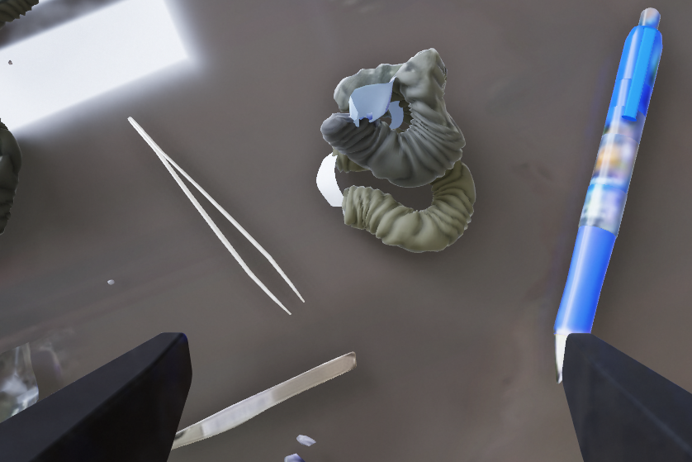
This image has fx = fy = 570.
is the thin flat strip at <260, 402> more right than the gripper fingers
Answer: No
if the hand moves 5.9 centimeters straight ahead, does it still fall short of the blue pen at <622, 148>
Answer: Yes
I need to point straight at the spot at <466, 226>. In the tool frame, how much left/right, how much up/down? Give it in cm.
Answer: Right: 3.2 centimeters, down: 1.9 centimeters
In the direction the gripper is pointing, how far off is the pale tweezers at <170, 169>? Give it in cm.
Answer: About 12.2 centimeters
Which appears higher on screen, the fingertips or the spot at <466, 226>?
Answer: The spot at <466, 226>
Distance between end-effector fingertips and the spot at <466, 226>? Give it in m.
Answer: About 0.117 meters
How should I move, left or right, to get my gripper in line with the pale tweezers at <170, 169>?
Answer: Left
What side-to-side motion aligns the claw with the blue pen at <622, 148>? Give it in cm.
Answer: Right: 9.1 centimeters
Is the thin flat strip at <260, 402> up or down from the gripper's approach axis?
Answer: Down
